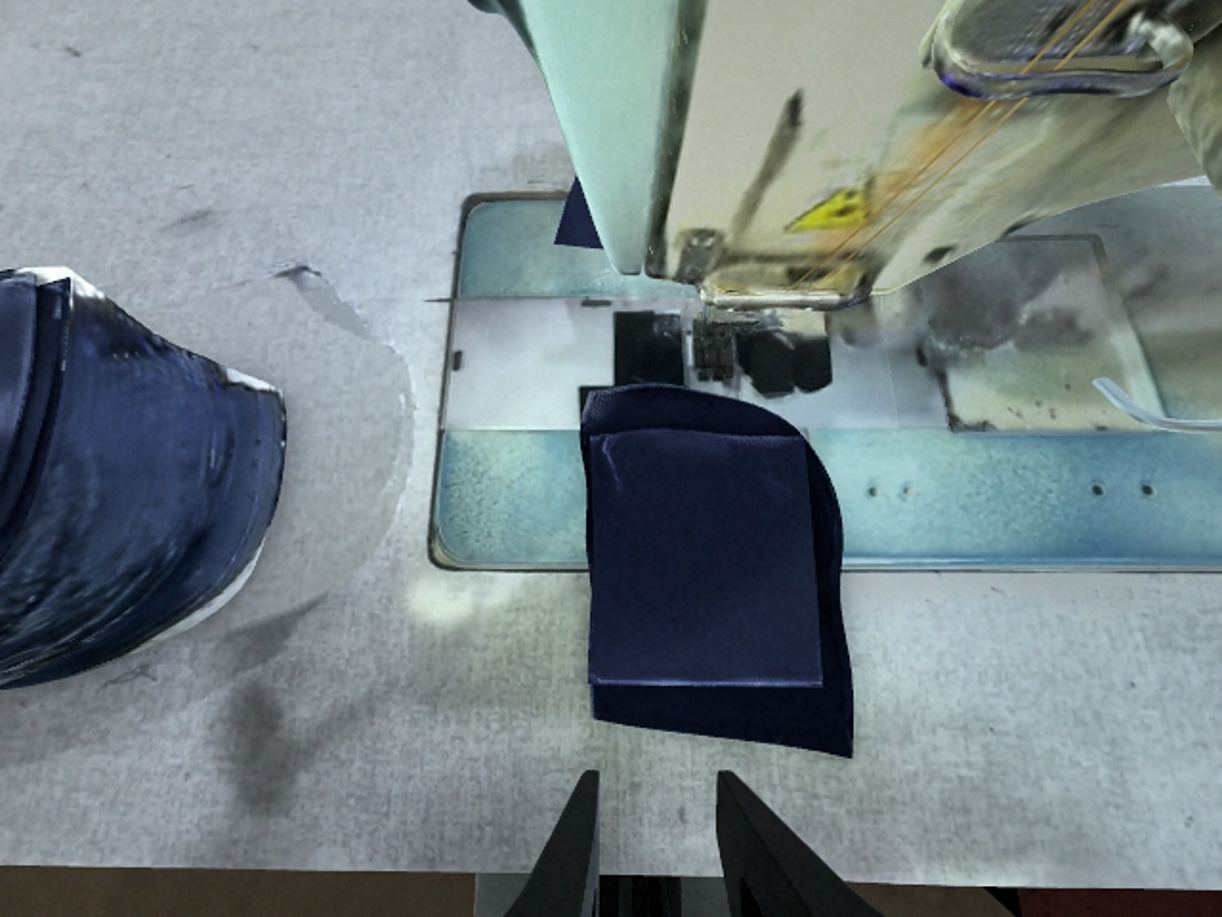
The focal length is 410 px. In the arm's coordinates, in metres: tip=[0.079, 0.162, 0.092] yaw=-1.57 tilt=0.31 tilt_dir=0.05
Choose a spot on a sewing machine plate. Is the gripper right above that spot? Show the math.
Sewing machine plate: at (539, 375)
Where the gripper would land: (638, 684)
Offset right in the image: about -0.043 m
Offset up in the image: about 0.127 m
Image right, in the arm's axes = (cos(yaw), sin(yaw)) = (cos(-1.57), sin(-1.57)) = (0.001, -1.000)
Image up, in the arm's axes = (-sin(yaw), cos(yaw)) = (1.000, 0.001)
Move = offset right * image right + offset up * image up = -0.043 * (0.001, -1.000) + 0.127 * (1.000, 0.001) = (0.127, 0.043) m
New position = tip + move = (0.079, 0.162) + (0.127, 0.043) = (0.206, 0.205) m
Length of the move = sqrt(0.127^2 + 0.043^2) = 0.134 m
Lined up (within 0.02 m)? 0.134 >= 0.02, so no
